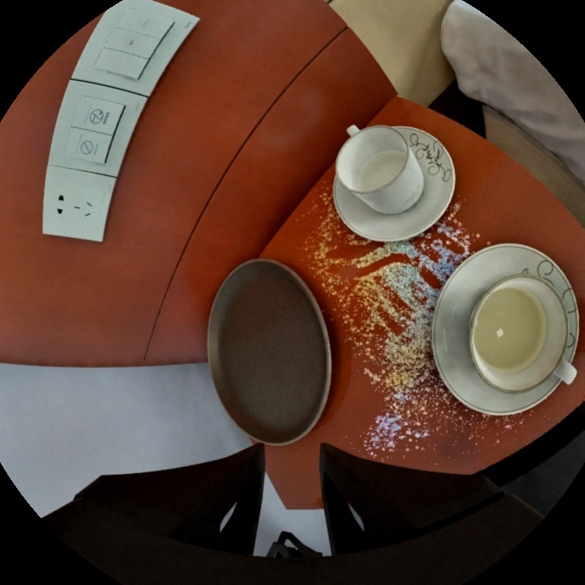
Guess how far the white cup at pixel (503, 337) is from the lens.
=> 0.118 m
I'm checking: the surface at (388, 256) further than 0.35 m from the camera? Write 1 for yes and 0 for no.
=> 0
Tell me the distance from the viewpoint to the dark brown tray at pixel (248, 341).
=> 0.359 m
